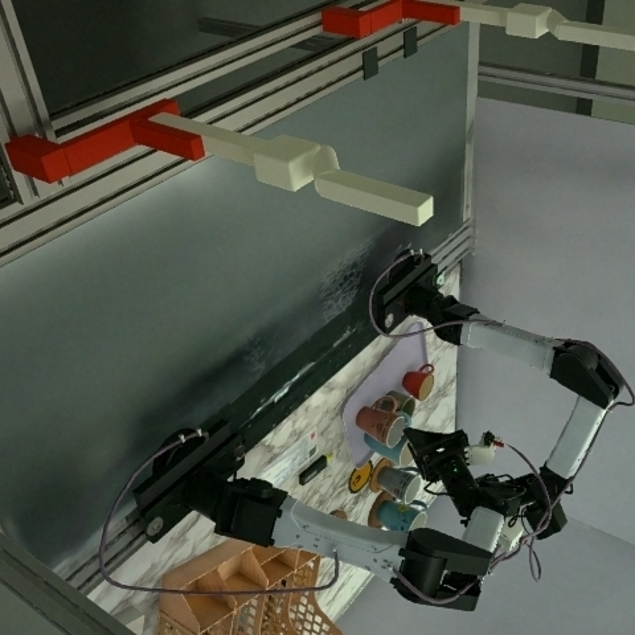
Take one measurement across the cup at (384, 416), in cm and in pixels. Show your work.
Real size ≈ 8.9 cm
Endpoints: (371, 436), (396, 400)
Apparent size = √((396 - 371)² + (436 - 400)²) = 44 px
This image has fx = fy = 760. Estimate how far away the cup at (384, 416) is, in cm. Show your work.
Depth = focal length × real size / apparent size = 760 × 8.9 / 44 = 153.7 cm
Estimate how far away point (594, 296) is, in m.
1.695
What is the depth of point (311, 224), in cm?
125.2
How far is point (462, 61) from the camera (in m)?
1.498
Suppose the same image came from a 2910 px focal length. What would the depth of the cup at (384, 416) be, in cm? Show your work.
Depth = focal length × real size / apparent size = 2910 × 8.9 / 44 = 588.6 cm
